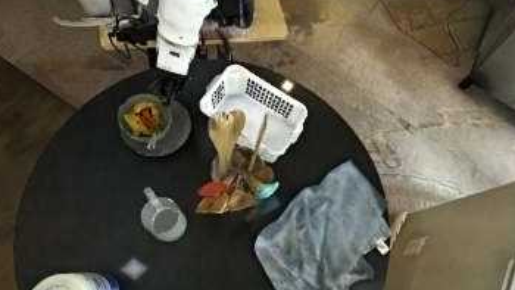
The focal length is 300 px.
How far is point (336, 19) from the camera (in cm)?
222.1
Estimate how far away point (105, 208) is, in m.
0.82
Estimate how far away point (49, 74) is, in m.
1.69
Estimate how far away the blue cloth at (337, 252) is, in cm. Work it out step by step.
True size ≈ 30.6 cm
Endpoints: (290, 203), (363, 279)
Apparent size = √((363 − 290)² + (279 − 203)²) = 105 px
Depth = focal length × true size / apparent size = 300 × 30.6 / 105 = 87.4 cm
